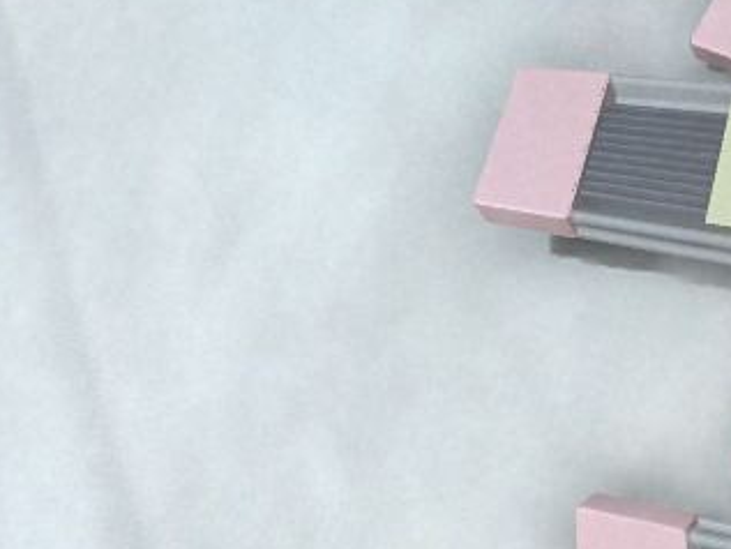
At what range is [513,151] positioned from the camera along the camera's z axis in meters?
0.09

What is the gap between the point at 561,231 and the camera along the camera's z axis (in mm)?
83

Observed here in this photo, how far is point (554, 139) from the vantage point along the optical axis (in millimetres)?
83

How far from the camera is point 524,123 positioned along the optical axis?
86mm

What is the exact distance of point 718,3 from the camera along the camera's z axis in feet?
0.27

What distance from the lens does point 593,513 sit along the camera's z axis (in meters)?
0.08

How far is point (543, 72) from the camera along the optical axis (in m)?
0.09
